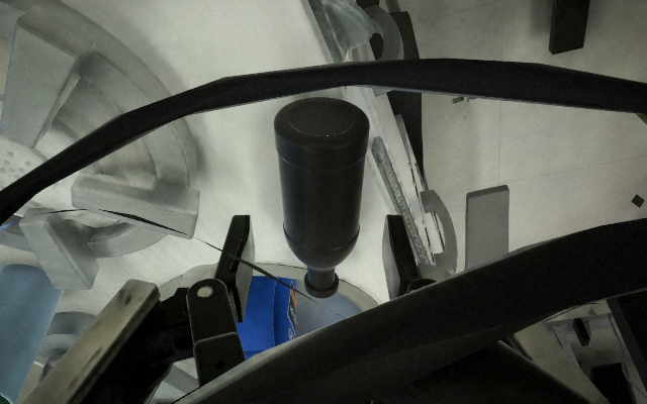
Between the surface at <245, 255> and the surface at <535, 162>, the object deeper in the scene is the surface at <535, 162>.
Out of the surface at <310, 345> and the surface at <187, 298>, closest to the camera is the surface at <310, 345>.
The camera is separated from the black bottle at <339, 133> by 0.144 metres.
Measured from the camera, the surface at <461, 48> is 1.070 metres away.
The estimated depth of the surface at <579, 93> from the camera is 0.063 metres.
